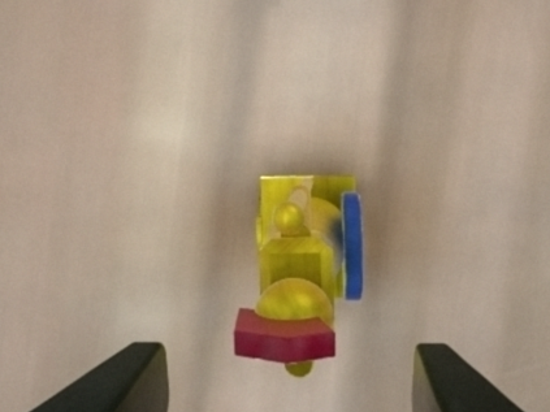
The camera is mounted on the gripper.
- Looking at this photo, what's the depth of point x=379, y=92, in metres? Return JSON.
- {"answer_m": 0.153}
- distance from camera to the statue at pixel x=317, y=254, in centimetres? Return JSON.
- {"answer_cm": 8.2}
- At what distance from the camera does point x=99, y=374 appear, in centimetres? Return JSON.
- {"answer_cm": 6.4}
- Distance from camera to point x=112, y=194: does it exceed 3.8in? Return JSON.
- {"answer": true}
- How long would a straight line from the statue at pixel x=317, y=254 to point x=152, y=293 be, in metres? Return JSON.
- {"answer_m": 0.097}
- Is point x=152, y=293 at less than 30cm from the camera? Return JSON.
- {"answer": true}
